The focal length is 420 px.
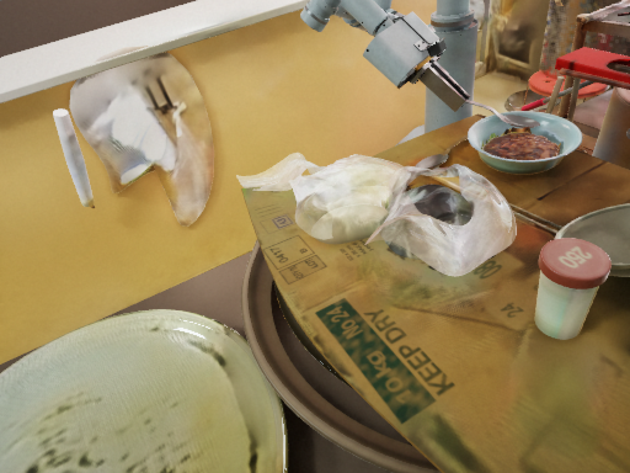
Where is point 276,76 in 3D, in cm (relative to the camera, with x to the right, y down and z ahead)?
(-14.1, -58.0, 153.5)

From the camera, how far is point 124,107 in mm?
1290

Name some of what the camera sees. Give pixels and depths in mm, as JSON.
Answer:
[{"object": "spoon", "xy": [530, 123], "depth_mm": 719}, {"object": "jar", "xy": [564, 295], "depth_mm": 448}, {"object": "white plastic bag", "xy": [137, 96], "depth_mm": 1290}]

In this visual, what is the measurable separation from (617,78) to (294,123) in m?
1.106

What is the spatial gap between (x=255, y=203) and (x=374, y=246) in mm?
223

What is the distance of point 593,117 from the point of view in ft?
5.147

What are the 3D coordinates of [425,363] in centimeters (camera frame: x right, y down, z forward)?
(12.4, 14.4, 47.6)

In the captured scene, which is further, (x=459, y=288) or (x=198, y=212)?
(x=198, y=212)

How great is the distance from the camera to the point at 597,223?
590mm

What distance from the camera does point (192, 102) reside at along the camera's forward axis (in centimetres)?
139.0

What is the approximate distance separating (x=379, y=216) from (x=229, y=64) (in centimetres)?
103.3

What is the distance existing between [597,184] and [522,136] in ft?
0.533

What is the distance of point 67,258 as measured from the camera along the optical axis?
4.903 ft

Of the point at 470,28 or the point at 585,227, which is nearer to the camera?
the point at 585,227

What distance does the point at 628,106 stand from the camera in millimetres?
887

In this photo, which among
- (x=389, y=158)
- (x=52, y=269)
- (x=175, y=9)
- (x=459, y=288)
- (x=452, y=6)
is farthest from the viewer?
(x=175, y=9)

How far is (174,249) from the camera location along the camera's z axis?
1678 mm

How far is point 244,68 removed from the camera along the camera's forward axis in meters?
1.467
